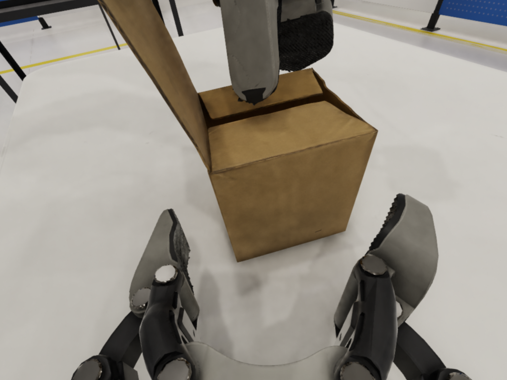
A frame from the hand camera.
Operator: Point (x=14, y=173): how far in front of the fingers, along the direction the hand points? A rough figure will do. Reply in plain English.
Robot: Ignoring sideways offset, point (x=14, y=173) is ahead of the fingertips along the gripper's axis by 0.10 metres.
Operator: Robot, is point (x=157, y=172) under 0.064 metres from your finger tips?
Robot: No
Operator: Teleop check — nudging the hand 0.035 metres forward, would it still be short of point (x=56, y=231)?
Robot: No
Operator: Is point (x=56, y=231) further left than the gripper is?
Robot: Yes
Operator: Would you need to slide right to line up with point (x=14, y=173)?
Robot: No
